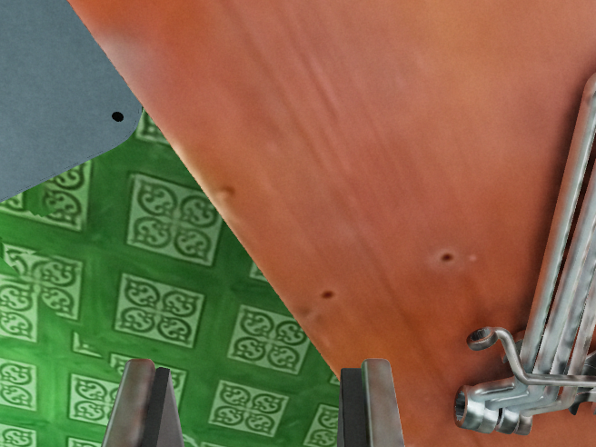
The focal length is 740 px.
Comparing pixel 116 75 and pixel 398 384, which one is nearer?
pixel 398 384

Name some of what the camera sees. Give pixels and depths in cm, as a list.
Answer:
- long offset ring wrench (554,247): 33.3 cm
- thin offset ring wrench (504,335): 37.6 cm

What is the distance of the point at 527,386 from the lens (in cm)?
39.6

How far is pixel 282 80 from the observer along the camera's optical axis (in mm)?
298

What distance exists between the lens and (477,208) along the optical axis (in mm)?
340

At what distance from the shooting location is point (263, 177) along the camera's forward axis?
1.081ft

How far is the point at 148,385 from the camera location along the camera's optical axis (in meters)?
0.105

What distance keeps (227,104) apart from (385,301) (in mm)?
138

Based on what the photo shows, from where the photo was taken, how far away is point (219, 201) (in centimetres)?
33.8

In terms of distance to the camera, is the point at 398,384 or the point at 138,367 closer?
the point at 138,367

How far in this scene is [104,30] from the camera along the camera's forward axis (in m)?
0.284

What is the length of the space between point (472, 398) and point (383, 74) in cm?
20.1

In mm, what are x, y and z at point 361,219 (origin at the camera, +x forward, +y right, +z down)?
(345, 30, -2)

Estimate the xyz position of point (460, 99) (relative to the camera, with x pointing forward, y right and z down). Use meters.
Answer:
(0.303, 0.067, -0.051)

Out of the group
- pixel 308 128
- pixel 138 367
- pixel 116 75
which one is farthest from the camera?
pixel 116 75

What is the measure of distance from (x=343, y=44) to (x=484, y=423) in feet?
0.779

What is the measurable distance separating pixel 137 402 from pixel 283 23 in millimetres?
207

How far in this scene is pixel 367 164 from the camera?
325mm
